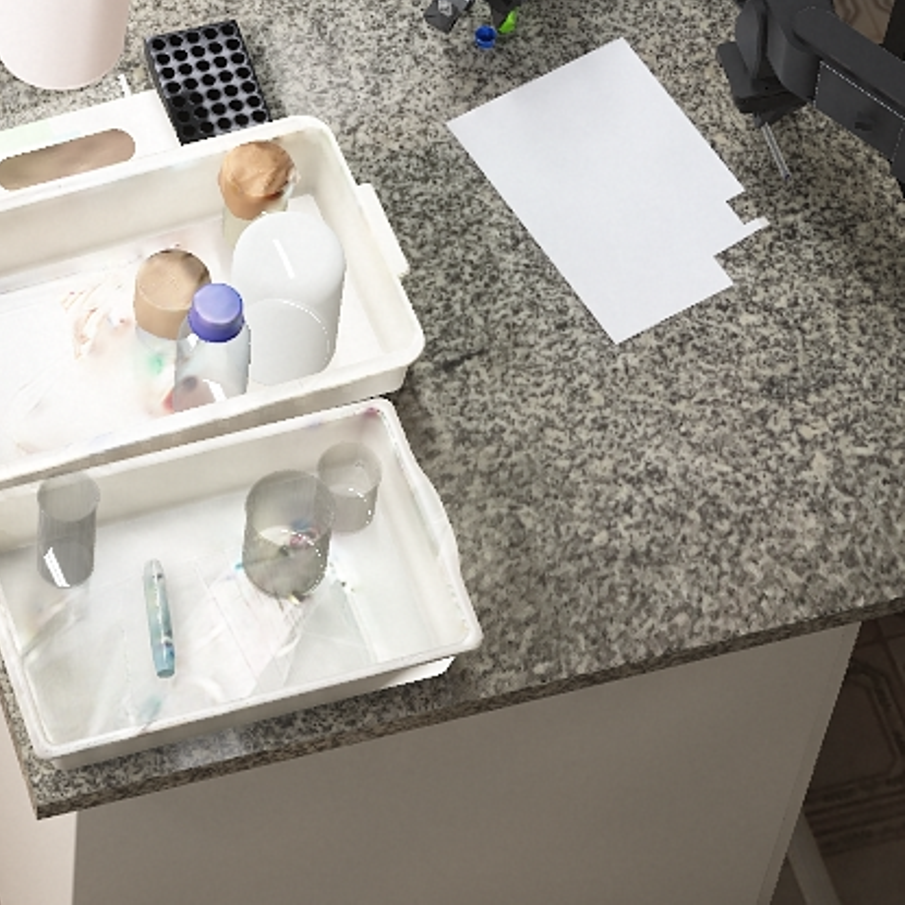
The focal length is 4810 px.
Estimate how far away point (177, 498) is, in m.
4.40
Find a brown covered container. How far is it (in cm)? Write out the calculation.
Location: (247, 186)
Edges: (220, 192), (293, 162)
Apparent size = sqrt((293 - 220)^2 + (192 - 162)^2) = 79 px
Physical size: about 7.5 cm
Depth = focal length * physical size / apparent size = 4810 * 7.5 / 79 = 456.6 cm
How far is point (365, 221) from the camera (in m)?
4.48
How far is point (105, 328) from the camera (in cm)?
451.0
